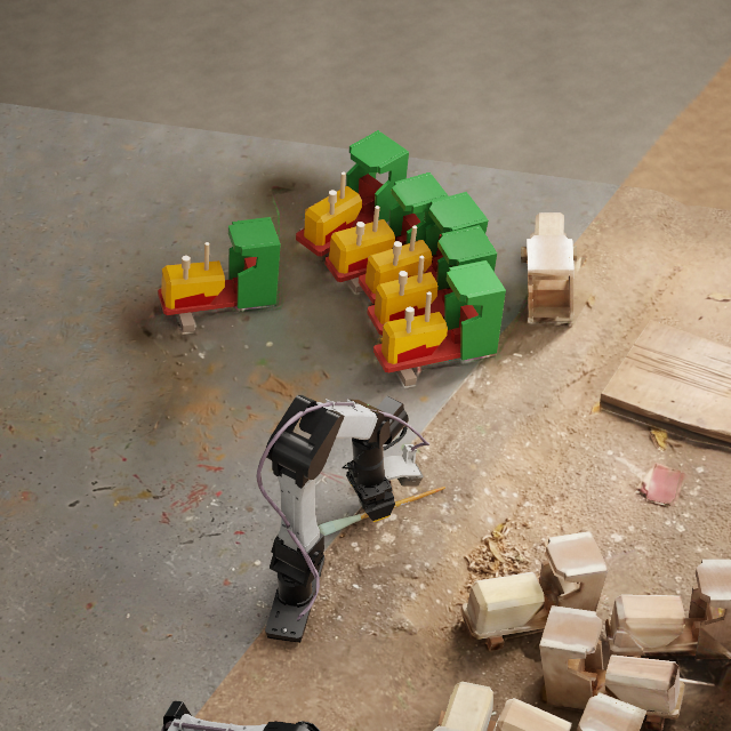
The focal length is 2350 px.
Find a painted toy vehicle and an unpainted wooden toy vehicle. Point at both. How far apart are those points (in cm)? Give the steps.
Painted toy vehicle: pixel (187, 297), depth ≈ 485.2 cm
Unpainted wooden toy vehicle: pixel (493, 613), depth ≈ 428.8 cm
Gap in the image plane ≈ 84.4 cm
Depth gap = 485.2 - 428.8 = 56.4 cm
Straight-line distance = sqrt(gap in the image plane^2 + depth gap^2) = sqrt(84.4^2 + 56.4^2) = 101.5 cm
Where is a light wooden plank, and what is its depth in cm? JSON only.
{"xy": [689, 395], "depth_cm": 469.3}
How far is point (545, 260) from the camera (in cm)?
474.0
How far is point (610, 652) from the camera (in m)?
4.30
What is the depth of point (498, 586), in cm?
430.8
